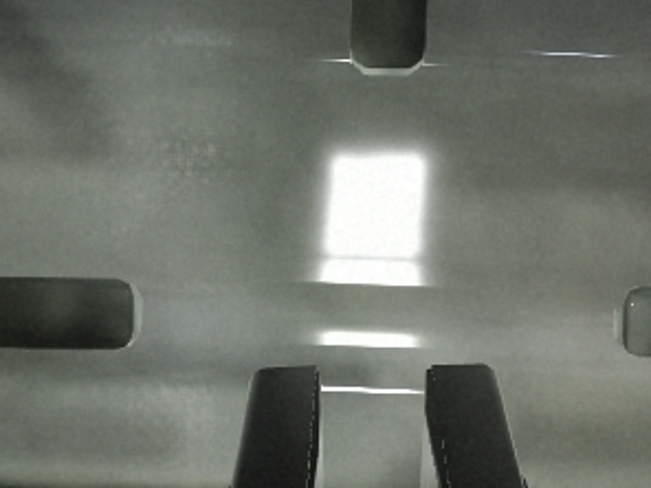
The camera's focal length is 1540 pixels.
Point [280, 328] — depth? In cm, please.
Depth: 21.0 centimetres.
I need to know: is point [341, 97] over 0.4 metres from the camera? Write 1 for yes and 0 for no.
0
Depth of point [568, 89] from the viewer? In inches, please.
Roughly 7.9 inches from the viewpoint.
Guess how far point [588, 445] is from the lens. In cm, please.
That's 21.1 centimetres.
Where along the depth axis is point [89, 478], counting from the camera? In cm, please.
About 21.4 centimetres.
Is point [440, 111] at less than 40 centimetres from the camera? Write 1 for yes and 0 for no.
1
